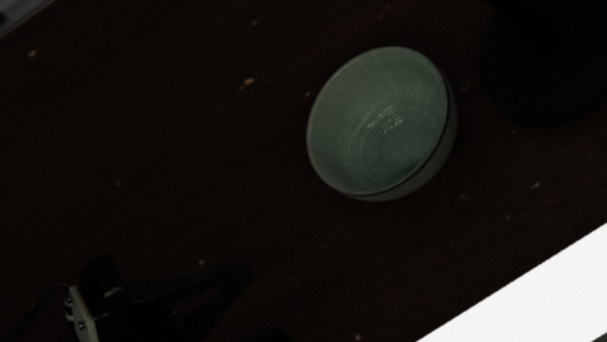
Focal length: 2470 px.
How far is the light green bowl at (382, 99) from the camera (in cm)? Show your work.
Real size: about 10.9 cm
Opposite edges: (325, 183), (439, 69)
Size in pixels = sqrt((439 - 325)^2 + (183 - 69)^2) = 161 px
Distance = focal length * real size / size in pixels = 2470 * 10.9 / 161 = 167.2 cm
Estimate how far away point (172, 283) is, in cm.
157.7
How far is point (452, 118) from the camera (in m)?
1.659
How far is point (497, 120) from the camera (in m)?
1.702
